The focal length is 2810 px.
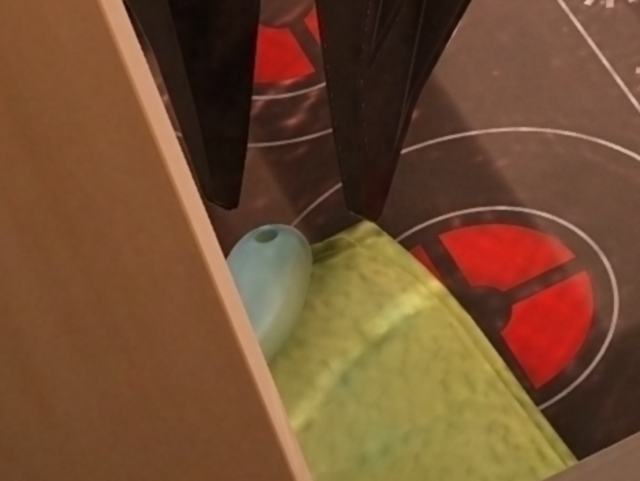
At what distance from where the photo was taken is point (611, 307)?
60.1cm

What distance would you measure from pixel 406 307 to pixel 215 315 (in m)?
0.185

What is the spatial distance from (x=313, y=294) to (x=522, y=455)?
0.067 metres

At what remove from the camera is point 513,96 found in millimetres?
647

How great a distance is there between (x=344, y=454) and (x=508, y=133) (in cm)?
9.7

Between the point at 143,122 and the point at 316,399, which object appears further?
the point at 316,399

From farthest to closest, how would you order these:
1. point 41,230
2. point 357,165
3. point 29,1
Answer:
point 357,165 > point 41,230 > point 29,1

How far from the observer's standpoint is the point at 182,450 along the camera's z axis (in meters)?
0.442

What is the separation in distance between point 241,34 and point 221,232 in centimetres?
5.5

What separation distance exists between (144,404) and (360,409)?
0.161 metres

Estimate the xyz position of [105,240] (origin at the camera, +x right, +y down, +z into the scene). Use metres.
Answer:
(-0.031, 0.000, 0.405)

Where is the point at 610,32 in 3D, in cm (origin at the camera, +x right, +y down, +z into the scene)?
(6.7, -4.8, 65.3)

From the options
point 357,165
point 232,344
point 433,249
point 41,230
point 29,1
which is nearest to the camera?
point 29,1

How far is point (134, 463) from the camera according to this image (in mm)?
441

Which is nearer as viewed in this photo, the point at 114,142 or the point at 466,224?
the point at 114,142

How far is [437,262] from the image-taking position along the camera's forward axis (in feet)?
2.035

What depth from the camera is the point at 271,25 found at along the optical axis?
0.681 metres

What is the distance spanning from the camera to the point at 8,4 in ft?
1.210

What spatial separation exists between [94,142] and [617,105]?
26.7 cm

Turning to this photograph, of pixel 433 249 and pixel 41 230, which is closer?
pixel 41 230

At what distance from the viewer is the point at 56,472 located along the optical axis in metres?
0.437

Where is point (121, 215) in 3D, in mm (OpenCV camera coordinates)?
(-29, -4, 402)

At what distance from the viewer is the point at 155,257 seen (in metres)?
0.410
